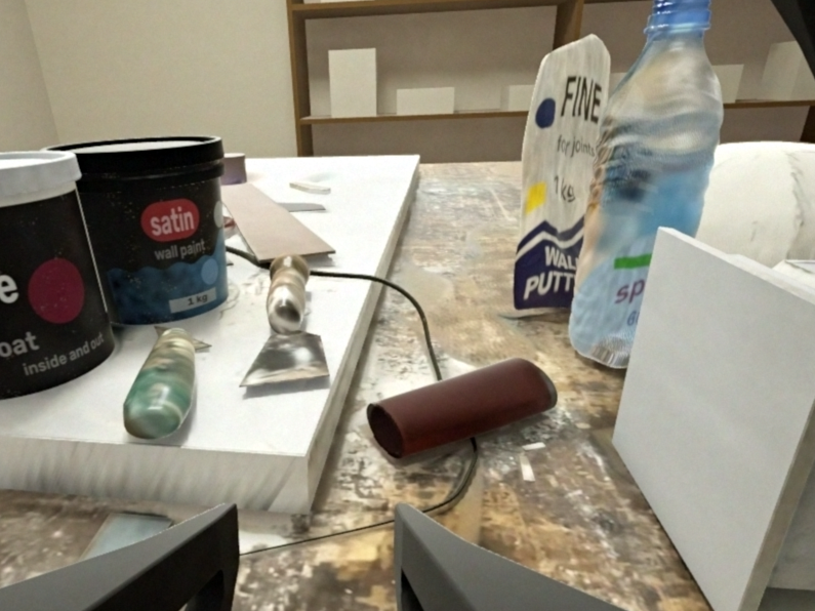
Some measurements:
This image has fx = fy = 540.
Would a 0.6m advance of the TCP along its approach vector fall short of the clear plastic water bottle located at (641, 175)?
no
Is the dark red cylinder located at (482, 411) less than 0.08m from the gripper's fingertips?
no
Need the vertical delta between the gripper's pointing axis and the black paint bucket located at (36, 280) in gripper coordinates. No need to be exact.
0.03m up in the tool frame.
Along the gripper's pointing direction, would the putty knife located at (173, 361) lie beyond a 0.12m advance?
yes
